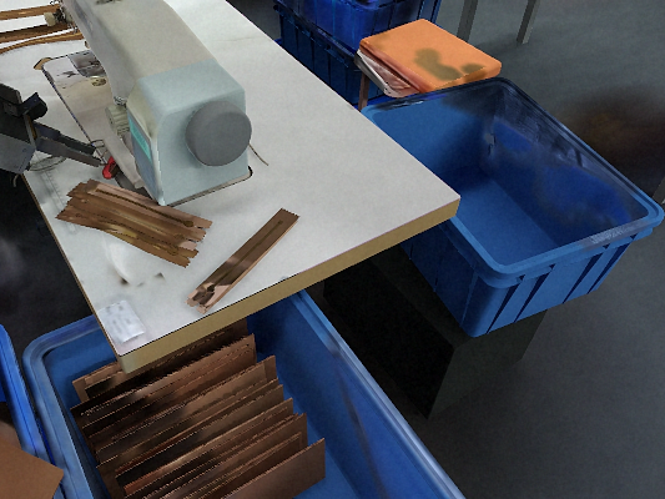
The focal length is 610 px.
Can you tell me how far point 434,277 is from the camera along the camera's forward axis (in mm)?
1354

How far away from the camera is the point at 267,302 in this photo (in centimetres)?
78.8

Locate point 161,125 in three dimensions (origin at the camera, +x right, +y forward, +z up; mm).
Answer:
(-192, 677, 139)

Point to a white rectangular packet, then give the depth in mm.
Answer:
(126, 322), 707 mm

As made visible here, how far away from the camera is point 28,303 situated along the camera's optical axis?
1.658m

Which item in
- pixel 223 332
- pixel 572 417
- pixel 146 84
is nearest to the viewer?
pixel 146 84

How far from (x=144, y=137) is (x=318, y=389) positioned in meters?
0.421

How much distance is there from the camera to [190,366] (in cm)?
82.0

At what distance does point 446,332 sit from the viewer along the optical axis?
4.278ft

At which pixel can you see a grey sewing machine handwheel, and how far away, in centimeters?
(215, 130), 68.6 centimeters

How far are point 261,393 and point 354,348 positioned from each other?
80.3cm

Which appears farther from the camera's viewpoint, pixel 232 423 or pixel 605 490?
pixel 605 490

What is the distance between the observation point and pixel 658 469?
1460mm

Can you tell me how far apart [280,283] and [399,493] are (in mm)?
299

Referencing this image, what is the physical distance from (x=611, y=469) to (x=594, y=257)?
556mm

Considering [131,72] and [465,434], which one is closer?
[131,72]

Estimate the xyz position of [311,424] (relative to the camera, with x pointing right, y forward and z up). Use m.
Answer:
(-0.033, 0.929, -0.268)

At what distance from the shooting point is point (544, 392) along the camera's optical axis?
158.3 cm

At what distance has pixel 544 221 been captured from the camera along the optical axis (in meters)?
1.525
